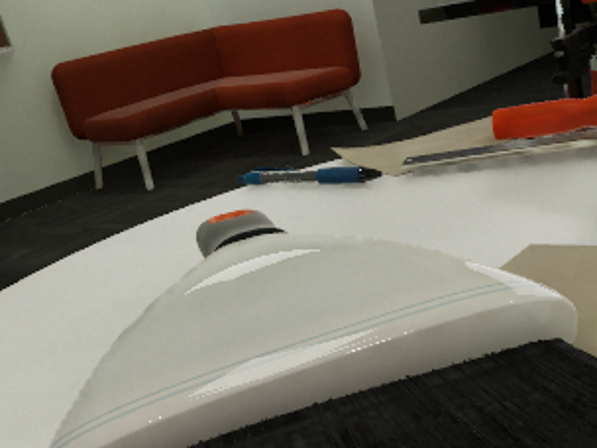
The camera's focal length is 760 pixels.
Question: what is distance of the white brush at (279, 366) to the camera
Roughly is fine.
Answer: ~20 centimeters

Question: what is distance of the blue pen at (271, 177) to the camera
Roughly is fine.
Answer: ~58 centimeters

Question: what is distance of the spot at (556, 362) to the camera
Roughly is fine.
Answer: ~19 centimeters

Question: what is distance of the spot at (67, 441) to the camera
Roughly is fine.
Answer: ~20 centimeters

Question: what is distance of the spot at (52, 285) to the camera
Roughly is fine.
Answer: ~45 centimeters

Question: what is distance of the spot at (203, 441) to the camera
Roughly is fine.
Answer: ~19 centimeters

Question: So how far is the bar clamp at (574, 116) from the blue pen at (271, 177)? Roughly is fine.
Answer: ~22 centimeters

